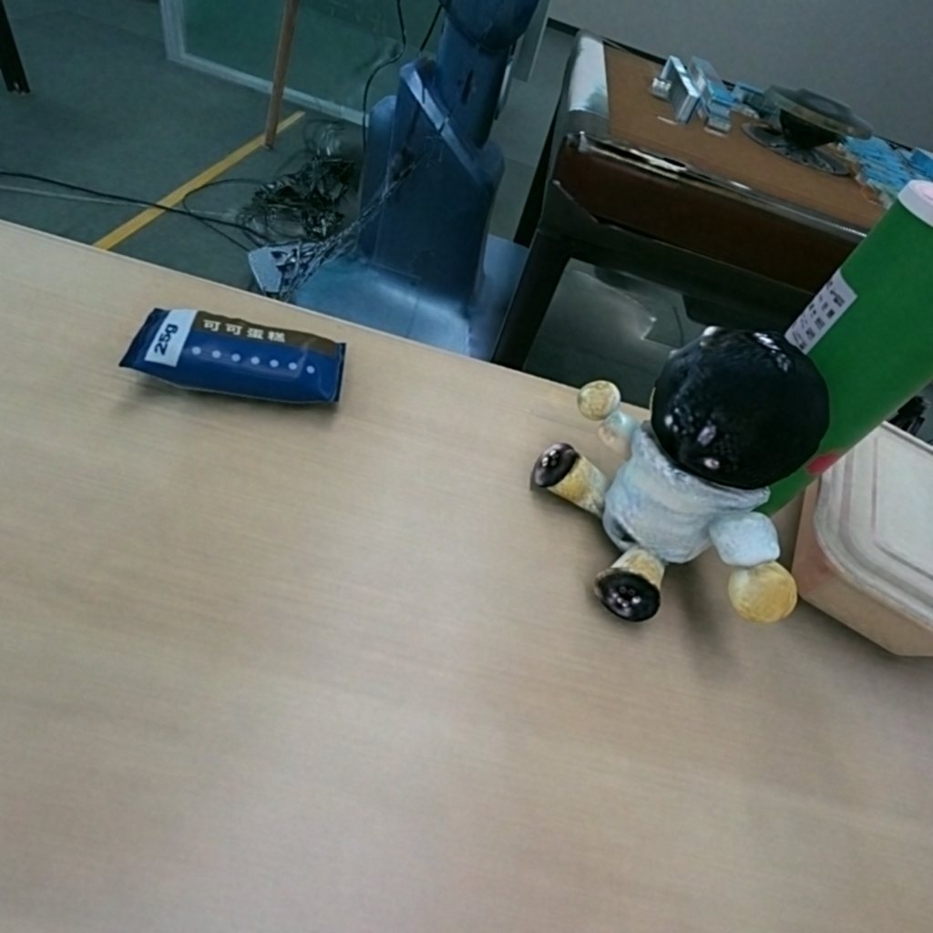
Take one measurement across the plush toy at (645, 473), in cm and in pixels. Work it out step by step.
Real size ≈ 13.6 cm
Endpoints: (533, 473), (789, 475)
Size in the image = √((789 − 533)² + (475 − 473)²) = 256 px
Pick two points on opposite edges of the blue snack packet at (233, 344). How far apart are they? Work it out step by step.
Real size ≈ 4.8 cm
Endpoints: (227, 393), (237, 318)
Size in the image = √((237 − 227)² + (393 − 318)²) = 76 px
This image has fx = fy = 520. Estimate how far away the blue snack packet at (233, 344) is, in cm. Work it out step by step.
Depth = focal length × real size / size in the image = 520 × 4.8 / 76 = 32.8 cm
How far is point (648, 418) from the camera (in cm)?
41.2
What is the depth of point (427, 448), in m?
0.334
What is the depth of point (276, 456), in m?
0.302
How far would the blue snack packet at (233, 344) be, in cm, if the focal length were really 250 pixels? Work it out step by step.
Depth = focal length × real size / size in the image = 250 × 4.8 / 76 = 15.8 cm
